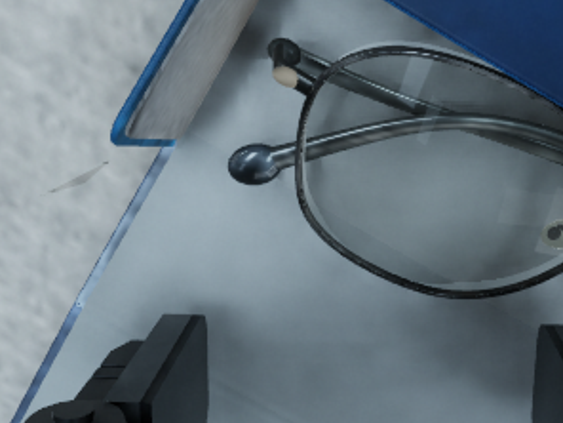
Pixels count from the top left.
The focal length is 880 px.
Q: What distance is there between the surface at (390, 420) and the surface at (284, 258) (centimetres)?
A: 3.7 cm
Q: how far away is the surface at (210, 69) from the camera in this shot
(Unit: centimetres)
A: 14.8 cm
Q: Distance from camera to the surface at (212, 143): does it exceed 9 cm?
A: yes
